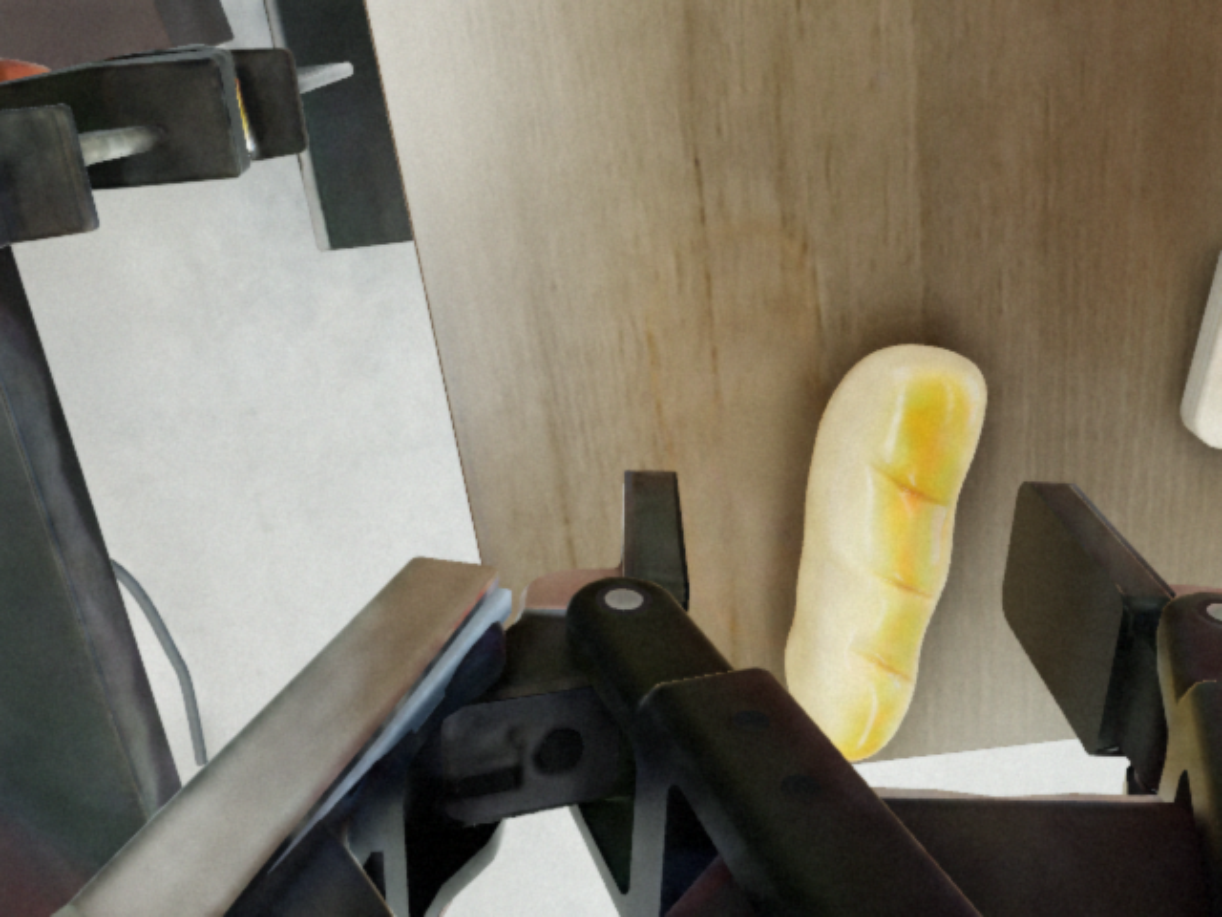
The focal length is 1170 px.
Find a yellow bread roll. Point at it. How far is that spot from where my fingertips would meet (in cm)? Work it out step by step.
Where the fingertips would meet: at (836, 526), depth ≈ 17.2 cm
Yellow bread roll: at (835, 650), depth ≈ 25.9 cm
Ahead = object depth - fingertip depth = 25.9 - 17.2 = 8.7 cm
Right of the fingertips ≈ 1.6 cm
Down from the fingertips ≈ 3.2 cm
Distance = sqrt(ahead^2 + right^2 + down^2) = sqrt(8.7^2 + 1.6^2 + 3.2^2) = 9.4 cm
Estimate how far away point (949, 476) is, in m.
0.246
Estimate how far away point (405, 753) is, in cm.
10.2
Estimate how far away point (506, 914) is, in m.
1.248
